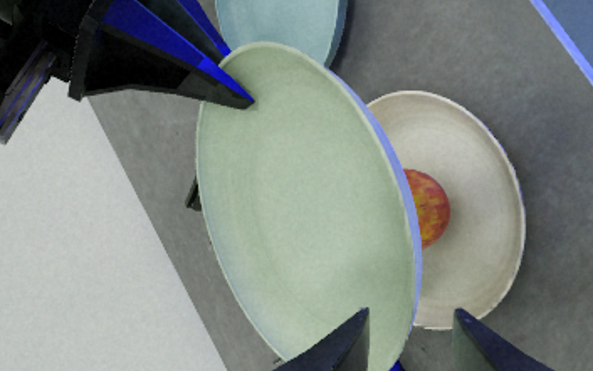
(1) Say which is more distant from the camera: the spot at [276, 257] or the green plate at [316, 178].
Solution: the spot at [276, 257]
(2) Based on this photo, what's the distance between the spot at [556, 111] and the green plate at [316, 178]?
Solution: approximately 162 millimeters
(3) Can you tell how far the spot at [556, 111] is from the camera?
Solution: approximately 230 millimeters
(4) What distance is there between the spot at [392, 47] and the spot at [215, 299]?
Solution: approximately 558 millimeters
